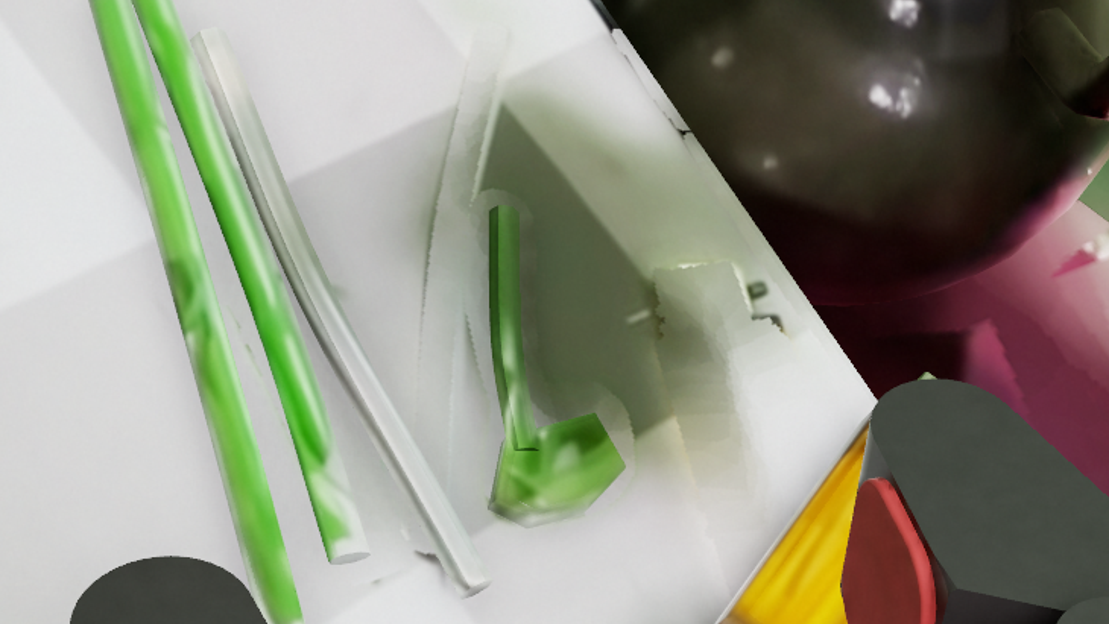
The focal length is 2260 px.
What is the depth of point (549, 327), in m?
0.46
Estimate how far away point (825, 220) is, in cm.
67.6
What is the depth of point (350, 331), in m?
0.43
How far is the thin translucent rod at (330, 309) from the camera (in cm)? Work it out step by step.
Physical size ≈ 12.6 cm
Edges: (196, 33), (471, 596)
Apparent size = √((471 - 196)² + (596 - 33)²) = 627 px
Depth = focal length · physical size / apparent size = 2260 · 12.6 / 627 = 45.4 cm
